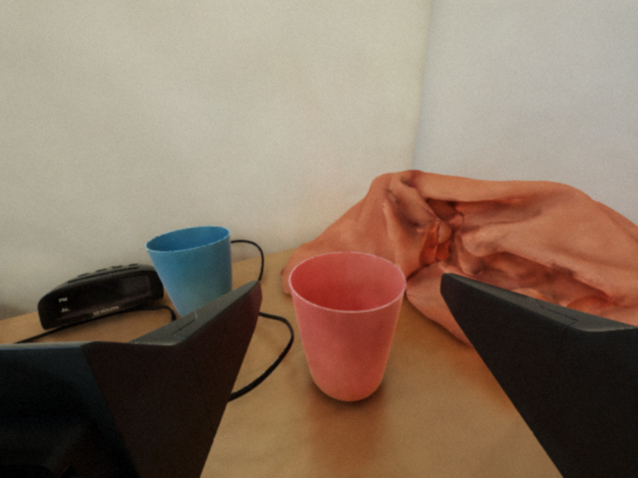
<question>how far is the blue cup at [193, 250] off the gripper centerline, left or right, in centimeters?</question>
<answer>12.8 centimeters left</answer>
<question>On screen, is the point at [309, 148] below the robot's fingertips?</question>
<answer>no</answer>
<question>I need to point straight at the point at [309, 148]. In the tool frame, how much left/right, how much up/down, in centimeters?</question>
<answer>3.6 centimeters left, then 8.6 centimeters up</answer>
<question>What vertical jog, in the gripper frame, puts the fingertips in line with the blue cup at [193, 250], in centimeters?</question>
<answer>1.6 centimeters down</answer>
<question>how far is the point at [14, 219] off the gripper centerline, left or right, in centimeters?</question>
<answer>34.9 centimeters left</answer>
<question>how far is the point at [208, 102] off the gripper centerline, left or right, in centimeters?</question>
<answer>16.7 centimeters left</answer>
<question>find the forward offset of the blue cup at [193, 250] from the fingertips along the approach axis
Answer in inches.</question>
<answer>3.6 inches</answer>
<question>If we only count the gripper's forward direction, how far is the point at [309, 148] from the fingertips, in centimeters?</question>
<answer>33.7 centimeters</answer>
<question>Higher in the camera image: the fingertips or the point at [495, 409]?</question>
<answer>the fingertips</answer>
